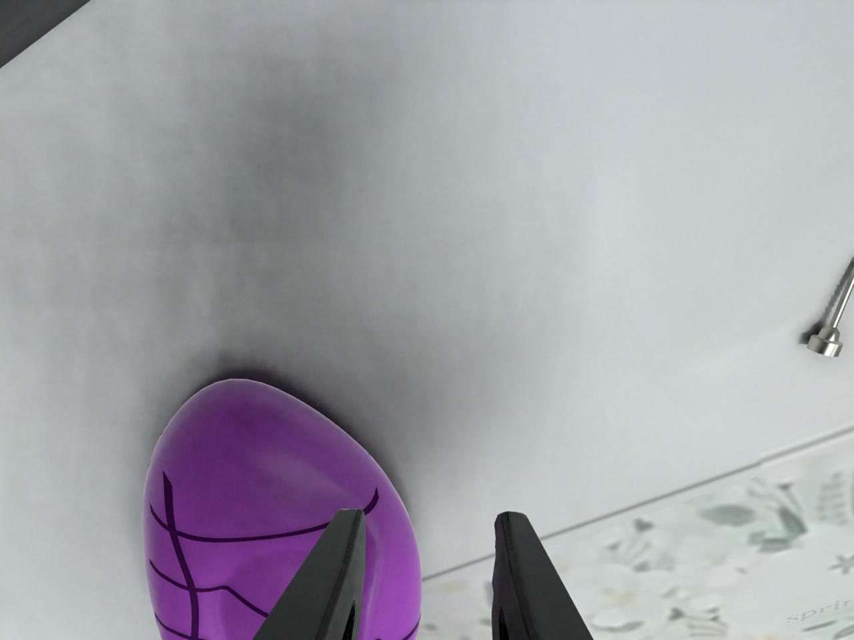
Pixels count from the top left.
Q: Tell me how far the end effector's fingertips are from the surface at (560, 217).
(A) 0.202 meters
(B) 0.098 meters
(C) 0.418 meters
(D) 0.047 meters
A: B
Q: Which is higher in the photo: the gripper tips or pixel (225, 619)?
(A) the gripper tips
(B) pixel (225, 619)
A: A
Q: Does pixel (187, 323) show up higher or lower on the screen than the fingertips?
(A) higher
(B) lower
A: A
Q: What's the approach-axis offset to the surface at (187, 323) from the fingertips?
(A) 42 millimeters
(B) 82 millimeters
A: B
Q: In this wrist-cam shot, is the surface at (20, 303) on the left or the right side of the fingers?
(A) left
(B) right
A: A
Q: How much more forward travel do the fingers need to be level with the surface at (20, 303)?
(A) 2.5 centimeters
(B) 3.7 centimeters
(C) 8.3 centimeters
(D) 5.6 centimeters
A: C
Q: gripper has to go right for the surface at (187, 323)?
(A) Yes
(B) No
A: B
